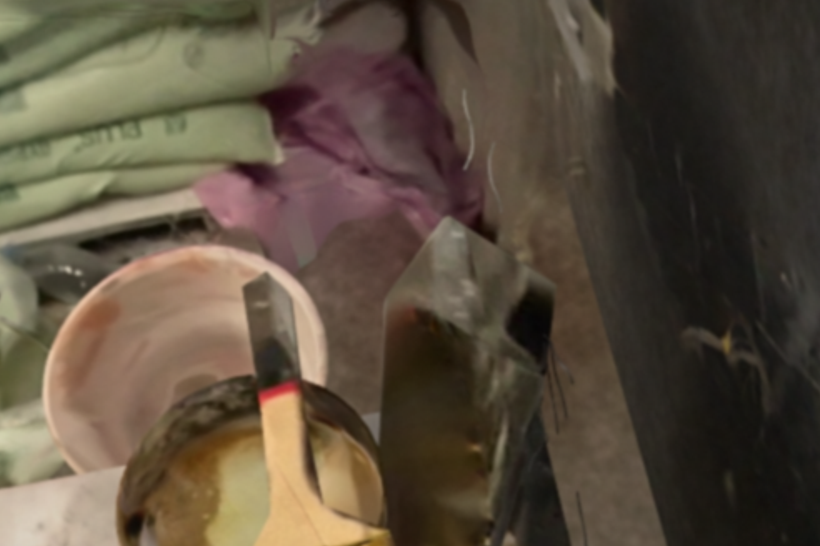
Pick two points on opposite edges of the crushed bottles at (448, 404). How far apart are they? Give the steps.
True span ≈ 10.2 cm
Endpoints: (380, 396), (538, 415)
Apparent span = √((538 − 380)² + (415 − 396)²) = 159 px
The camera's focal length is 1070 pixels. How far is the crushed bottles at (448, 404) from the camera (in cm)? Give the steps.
Distance = focal length × true span ÷ apparent span = 1070 × 10.2 ÷ 159 = 68.6 cm
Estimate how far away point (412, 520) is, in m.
0.62
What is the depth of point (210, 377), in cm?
111.8
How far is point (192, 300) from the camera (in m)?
1.09
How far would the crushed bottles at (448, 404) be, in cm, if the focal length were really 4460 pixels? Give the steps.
Distance = focal length × true span ÷ apparent span = 4460 × 10.2 ÷ 159 = 286.1 cm
